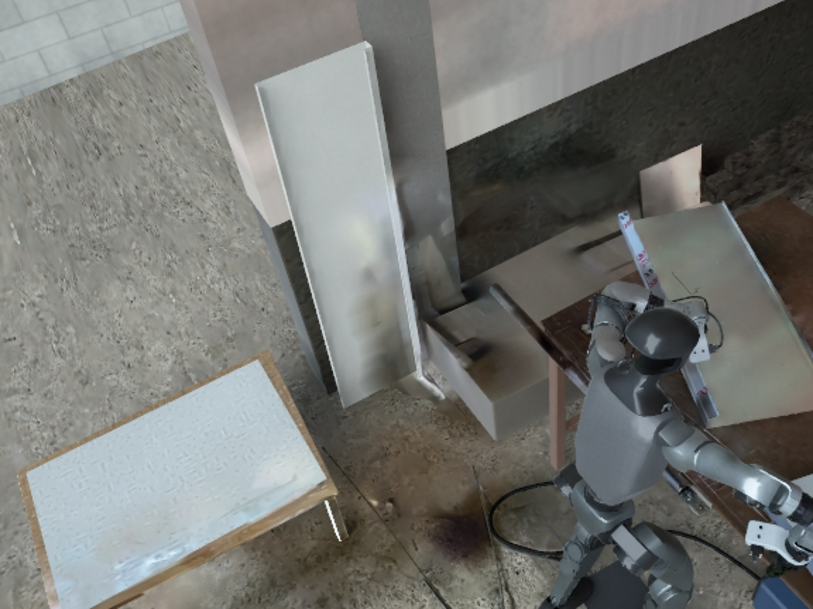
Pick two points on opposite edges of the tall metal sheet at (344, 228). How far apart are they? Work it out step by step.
True size ~ 33.9 cm
Edges: (297, 241), (399, 214)
Size in the image = sqrt((399 - 297)**2 + (241 - 214)**2) = 106 px
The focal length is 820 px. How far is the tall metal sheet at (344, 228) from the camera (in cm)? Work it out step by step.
Depth = focal length * true size / size in the image = 820 * 33.9 / 106 = 262.2 cm
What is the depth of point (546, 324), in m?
2.32
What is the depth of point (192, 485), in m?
2.62
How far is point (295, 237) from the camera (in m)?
2.64
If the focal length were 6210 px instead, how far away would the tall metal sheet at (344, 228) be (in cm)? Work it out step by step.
Depth = focal length * true size / size in the image = 6210 * 33.9 / 106 = 1986.0 cm
